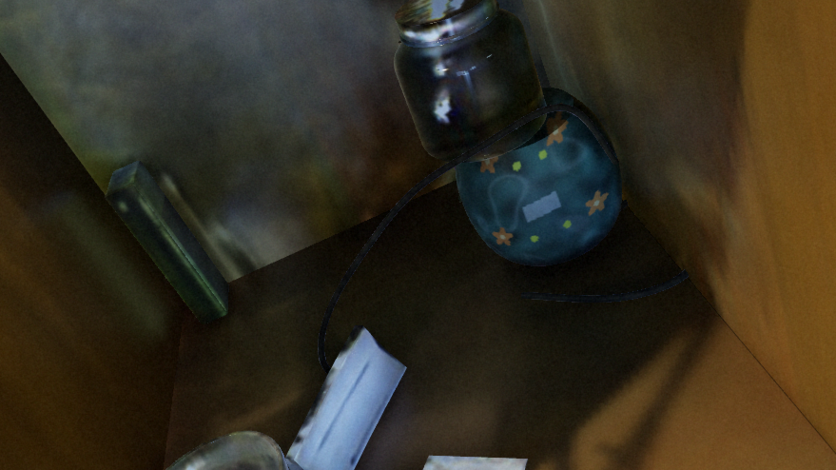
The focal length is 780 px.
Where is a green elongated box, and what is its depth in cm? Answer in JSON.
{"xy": [150, 225], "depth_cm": 53.8}
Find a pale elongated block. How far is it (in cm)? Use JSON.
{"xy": [321, 455], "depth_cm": 41.1}
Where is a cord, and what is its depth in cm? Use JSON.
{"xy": [403, 203], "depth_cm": 43.2}
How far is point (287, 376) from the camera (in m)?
0.51
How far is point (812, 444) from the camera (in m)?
0.34
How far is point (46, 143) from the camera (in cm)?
51.4
